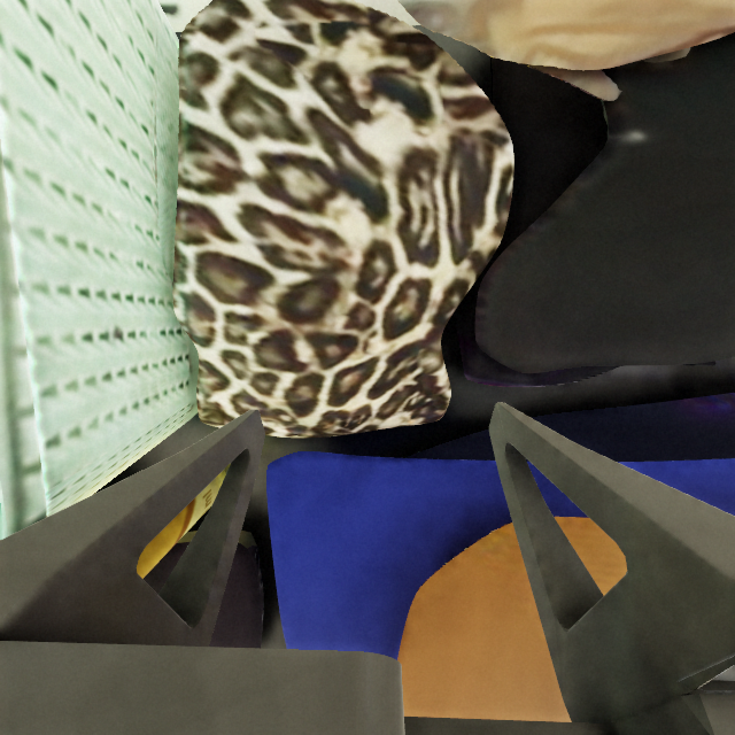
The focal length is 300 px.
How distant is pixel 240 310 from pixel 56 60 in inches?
3.92

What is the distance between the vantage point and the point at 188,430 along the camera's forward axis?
0.721 feet

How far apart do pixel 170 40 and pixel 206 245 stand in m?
0.134

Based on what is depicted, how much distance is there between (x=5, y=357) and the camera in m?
0.081

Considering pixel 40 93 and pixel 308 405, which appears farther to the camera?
pixel 308 405

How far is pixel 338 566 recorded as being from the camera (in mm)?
168

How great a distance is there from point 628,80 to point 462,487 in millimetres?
173

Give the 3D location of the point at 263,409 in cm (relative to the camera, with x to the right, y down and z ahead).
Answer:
(-6.4, 2.6, 18.4)

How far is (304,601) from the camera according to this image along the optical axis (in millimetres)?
174

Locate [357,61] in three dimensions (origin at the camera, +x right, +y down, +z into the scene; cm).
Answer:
(-0.4, -13.9, 13.6)

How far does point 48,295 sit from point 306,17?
0.552 ft

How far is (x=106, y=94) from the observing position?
0.124 meters

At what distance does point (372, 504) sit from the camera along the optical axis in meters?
0.160

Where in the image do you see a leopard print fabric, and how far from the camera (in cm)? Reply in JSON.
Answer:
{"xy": [314, 289], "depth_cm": 13.7}

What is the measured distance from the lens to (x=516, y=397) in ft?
0.691

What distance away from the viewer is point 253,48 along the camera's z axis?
0.477 feet

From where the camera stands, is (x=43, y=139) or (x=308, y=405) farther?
(x=308, y=405)

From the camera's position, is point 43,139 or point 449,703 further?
point 449,703
